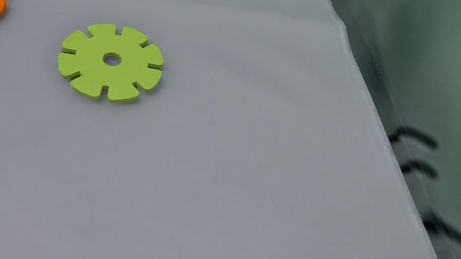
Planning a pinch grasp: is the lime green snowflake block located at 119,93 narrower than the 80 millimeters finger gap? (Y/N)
Y
